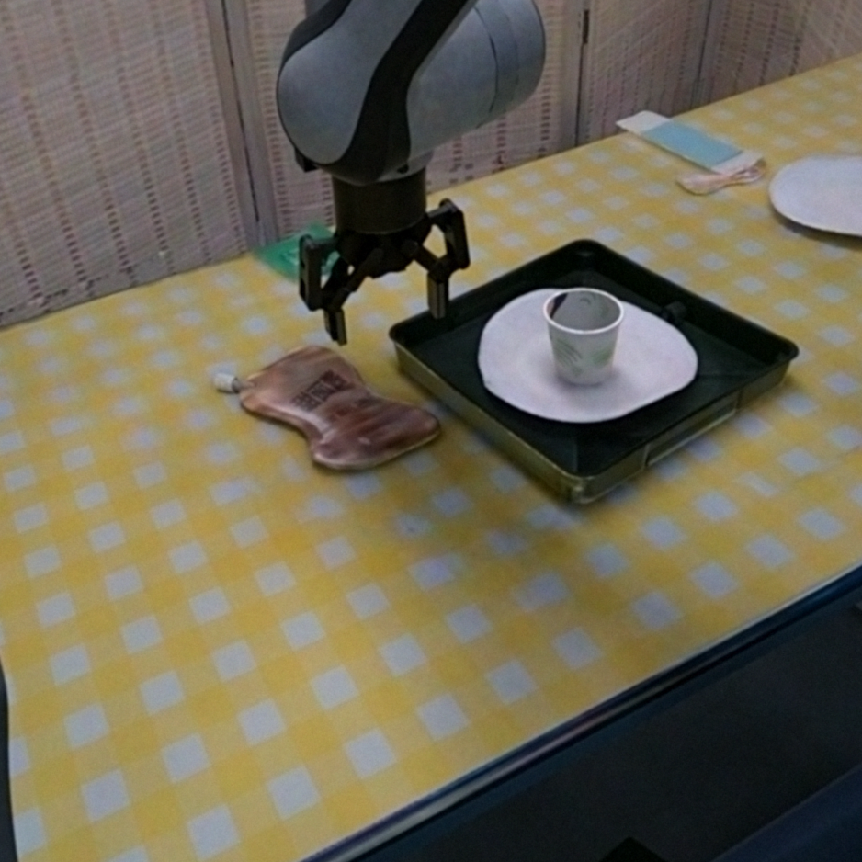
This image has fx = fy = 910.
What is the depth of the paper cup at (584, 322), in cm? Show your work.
Actual size ≈ 8.9 cm
Edges: (584, 288), (584, 384)
Size in the image = 384 - 288 = 96 px
Depth = focal length * actual size / size in the image = 910 * 8.9 / 96 = 84.4 cm
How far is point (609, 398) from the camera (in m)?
0.839
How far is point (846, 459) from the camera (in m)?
0.758
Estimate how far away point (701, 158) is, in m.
1.188
